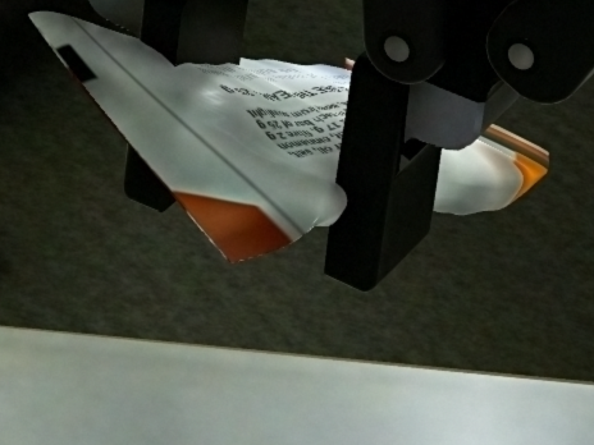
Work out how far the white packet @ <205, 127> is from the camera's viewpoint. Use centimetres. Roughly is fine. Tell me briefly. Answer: The scene depth at the white packet @ <205, 127> is 43 centimeters.
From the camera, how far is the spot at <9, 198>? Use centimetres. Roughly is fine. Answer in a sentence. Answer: The camera's distance to the spot at <9, 198> comes out to 154 centimeters.
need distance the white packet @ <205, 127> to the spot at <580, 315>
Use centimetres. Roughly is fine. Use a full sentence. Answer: As the crow flies, the white packet @ <205, 127> to the spot at <580, 315> is 113 centimeters.
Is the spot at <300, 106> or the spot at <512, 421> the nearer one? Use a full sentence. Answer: Depth-wise, of the spot at <300, 106> and the spot at <512, 421>, the nearer is the spot at <300, 106>.
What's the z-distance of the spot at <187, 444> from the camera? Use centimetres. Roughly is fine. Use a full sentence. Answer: Relative to the camera, the spot at <187, 444> sits at a depth of 68 centimeters.
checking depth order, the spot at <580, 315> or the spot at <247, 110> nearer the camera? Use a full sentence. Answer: Of the spot at <580, 315> and the spot at <247, 110>, the camera is closer to the spot at <247, 110>.
